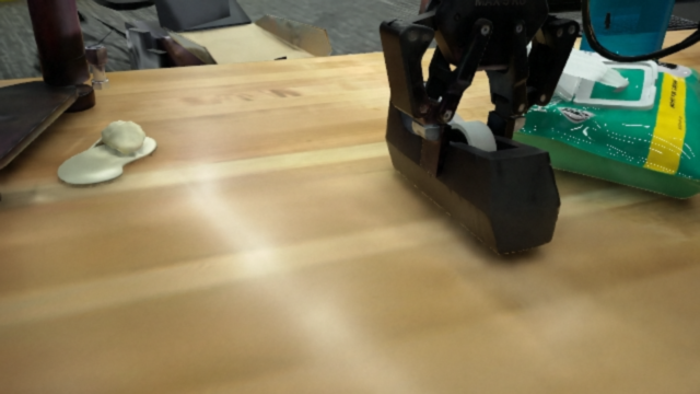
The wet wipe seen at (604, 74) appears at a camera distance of 53.0 cm.
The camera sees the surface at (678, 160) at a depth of 45.4 cm.
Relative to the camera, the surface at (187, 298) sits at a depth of 35.0 cm.
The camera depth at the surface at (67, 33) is 55.1 cm.
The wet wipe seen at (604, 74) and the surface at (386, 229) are 25.3 cm apart.
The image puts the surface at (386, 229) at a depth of 42.3 cm.
